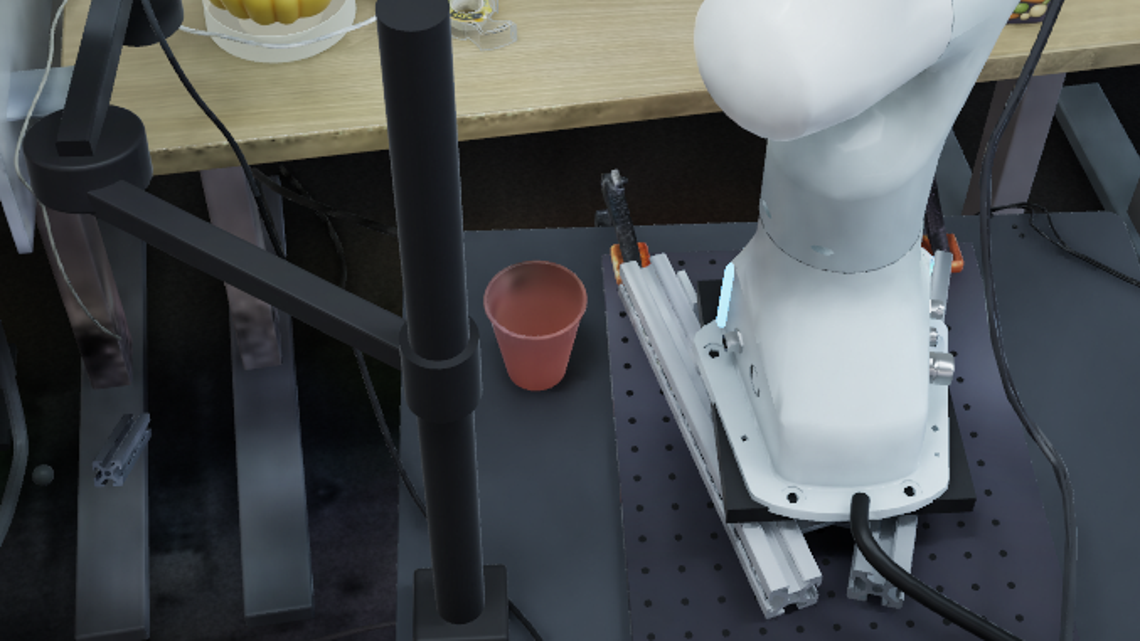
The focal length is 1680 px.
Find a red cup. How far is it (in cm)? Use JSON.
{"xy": [534, 354], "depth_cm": 122.7}
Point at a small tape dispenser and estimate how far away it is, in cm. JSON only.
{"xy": [500, 34], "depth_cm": 146.0}
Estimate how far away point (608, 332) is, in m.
1.305
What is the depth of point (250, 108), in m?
1.407
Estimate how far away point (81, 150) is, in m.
0.993
